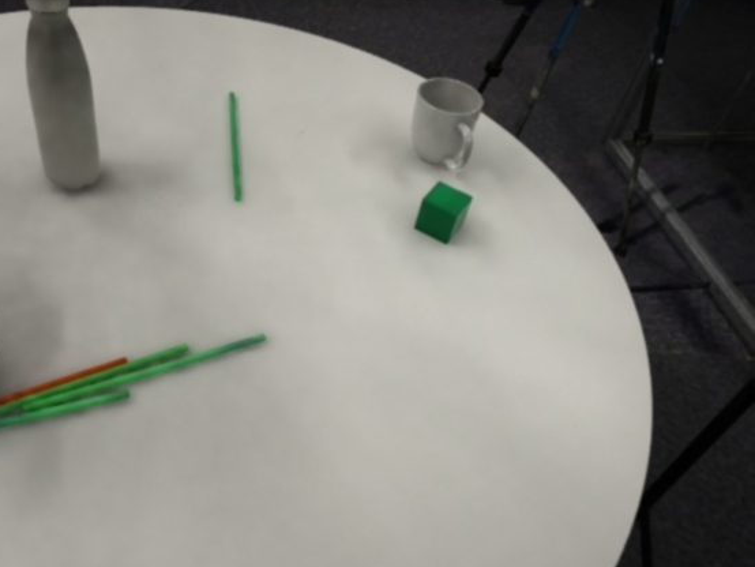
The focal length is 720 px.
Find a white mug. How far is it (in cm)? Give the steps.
Location: (432, 142)
Opposite edges: (433, 164), (454, 80)
Size in the image = sqrt((454 - 433)^2 + (164 - 80)^2) = 87 px
True size ≈ 12.2 cm
Distance from the camera = focal length * true size / size in the image = 720 * 12.2 / 87 = 101.0 cm
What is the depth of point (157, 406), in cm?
70.6
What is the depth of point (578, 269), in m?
0.926
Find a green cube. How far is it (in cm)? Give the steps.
Location: (443, 205)
Opposite edges: (430, 236), (454, 188)
Size in the image = sqrt((454 - 430)^2 + (236 - 188)^2) = 54 px
True size ≈ 6.9 cm
Distance from the camera = focal length * true size / size in the image = 720 * 6.9 / 54 = 92.0 cm
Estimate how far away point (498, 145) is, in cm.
109.9
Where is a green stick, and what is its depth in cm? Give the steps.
Location: (232, 346)
Opposite edges: (23, 409), (265, 336)
Size in the image = sqrt((265 - 23)^2 + (409 - 336)^2) = 253 px
True size ≈ 24.7 cm
Distance from the camera = focal length * true size / size in the image = 720 * 24.7 / 253 = 70.3 cm
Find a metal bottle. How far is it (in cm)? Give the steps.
Location: (78, 157)
Opposite edges: (30, 101), (92, 92)
Size in the image = sqrt((92 - 30)^2 + (101 - 92)^2) = 63 px
True size ≈ 6.9 cm
Distance from the camera = focal length * true size / size in the image = 720 * 6.9 / 63 = 78.9 cm
